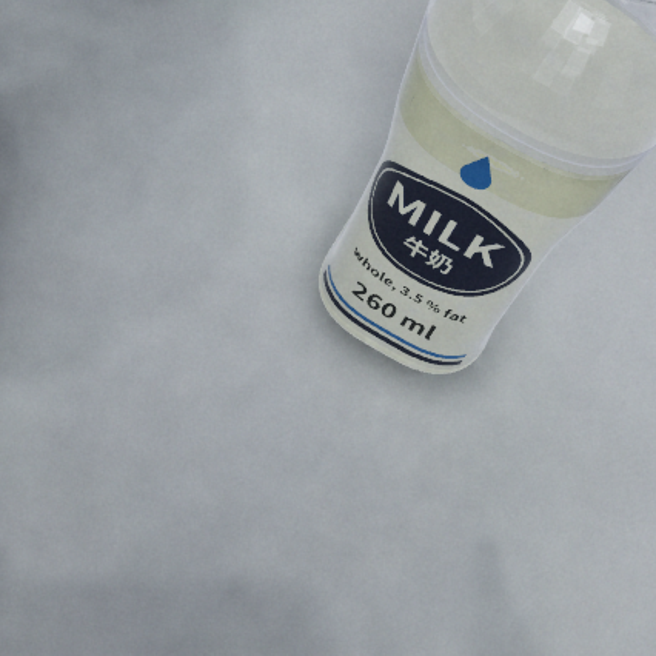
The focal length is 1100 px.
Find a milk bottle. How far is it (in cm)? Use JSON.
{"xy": [522, 54], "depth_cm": 19.6}
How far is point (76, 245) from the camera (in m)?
0.28
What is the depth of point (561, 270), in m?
0.32
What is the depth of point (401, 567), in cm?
26.1
